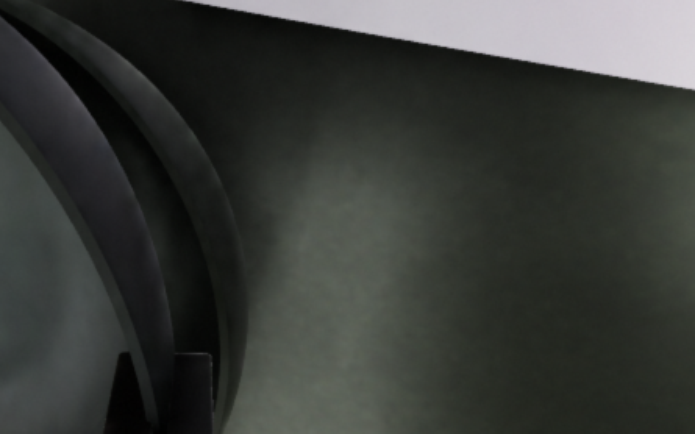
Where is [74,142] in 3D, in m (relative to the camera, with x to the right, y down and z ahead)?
(-0.041, -0.011, 0.101)

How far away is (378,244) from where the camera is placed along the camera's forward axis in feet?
0.70

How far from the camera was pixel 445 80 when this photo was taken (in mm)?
194

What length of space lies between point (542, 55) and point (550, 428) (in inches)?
4.41

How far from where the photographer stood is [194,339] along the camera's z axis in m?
0.22

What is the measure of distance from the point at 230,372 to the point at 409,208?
0.242 feet

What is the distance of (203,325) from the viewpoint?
0.21 meters

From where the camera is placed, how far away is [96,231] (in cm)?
9.5

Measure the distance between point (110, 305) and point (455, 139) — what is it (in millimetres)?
101

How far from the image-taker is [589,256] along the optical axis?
0.680 ft

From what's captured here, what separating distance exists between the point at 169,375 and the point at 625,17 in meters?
0.12

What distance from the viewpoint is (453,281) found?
0.21 metres

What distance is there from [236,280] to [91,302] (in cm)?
3.6

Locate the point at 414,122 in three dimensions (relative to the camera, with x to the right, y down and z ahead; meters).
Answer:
(0.017, -0.026, 0.199)

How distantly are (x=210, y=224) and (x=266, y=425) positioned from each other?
0.11 meters

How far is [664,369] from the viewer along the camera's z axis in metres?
0.22

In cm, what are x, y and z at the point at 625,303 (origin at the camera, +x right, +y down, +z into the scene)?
(7.1, 2.2, 21.1)

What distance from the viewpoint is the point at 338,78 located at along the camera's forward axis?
0.20 meters
